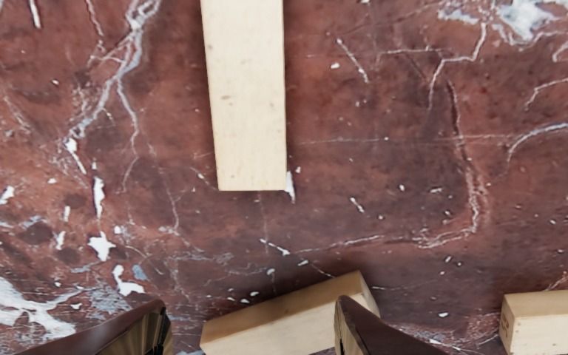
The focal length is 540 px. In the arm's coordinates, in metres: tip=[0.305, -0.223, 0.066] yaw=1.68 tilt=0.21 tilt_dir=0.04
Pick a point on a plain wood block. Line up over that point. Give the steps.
Plain wood block: at (242, 66)
Going straight down, the gripper lands at: (261, 205)
Error right in the image ≈ -0.003 m
Error up in the image ≈ 0.061 m
Image right, in the arm's axes = (cos(yaw), sin(yaw)) = (cos(1.68), sin(1.68)) = (-0.109, 0.994)
Image up, in the arm's axes = (-sin(yaw), cos(yaw)) = (-0.994, -0.109)
Move = error right × image right + error up × image up = -0.003 × (-0.109, 0.994) + 0.061 × (-0.994, -0.109) = (-0.060, -0.010) m
New position = tip + move = (0.305, -0.223) + (-0.060, -0.010) = (0.245, -0.233) m
Length of the move = √((-0.060)² + (-0.010)²) = 0.061 m
Lined up before moving (within 0.02 m)? 0.061 ≥ 0.02, so no
